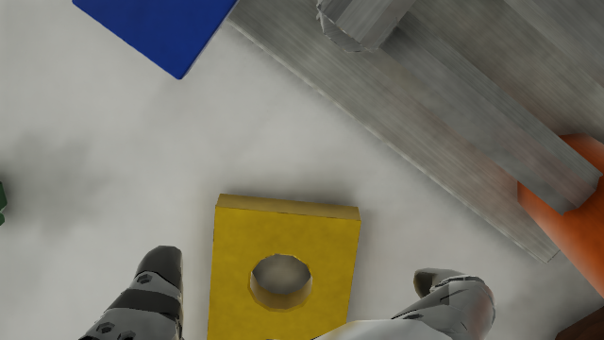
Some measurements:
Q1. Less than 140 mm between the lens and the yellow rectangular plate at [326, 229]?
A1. No

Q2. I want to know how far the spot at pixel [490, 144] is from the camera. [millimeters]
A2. 181 mm

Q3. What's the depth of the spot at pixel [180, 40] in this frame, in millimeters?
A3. 166 mm

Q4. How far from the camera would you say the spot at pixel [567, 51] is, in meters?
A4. 0.16 m

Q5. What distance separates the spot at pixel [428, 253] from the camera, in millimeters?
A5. 257 mm

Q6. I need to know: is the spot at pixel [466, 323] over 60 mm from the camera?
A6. Yes

